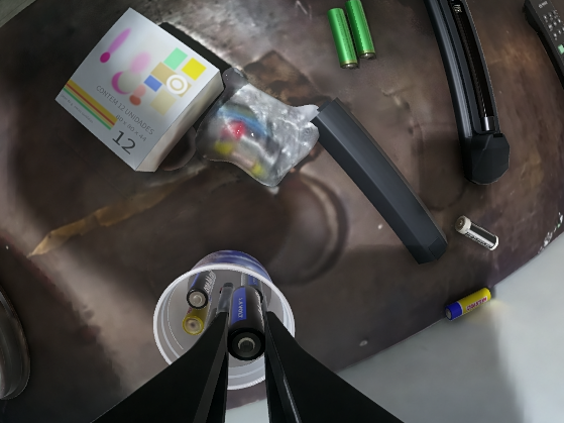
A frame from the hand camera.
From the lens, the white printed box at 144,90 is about 17.7 cm away.
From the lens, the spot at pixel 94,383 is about 23.6 cm away.
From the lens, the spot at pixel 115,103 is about 17.5 cm away.
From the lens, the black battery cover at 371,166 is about 22.8 cm away.
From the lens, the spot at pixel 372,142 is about 22.8 cm away.
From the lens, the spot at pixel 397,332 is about 26.1 cm away.
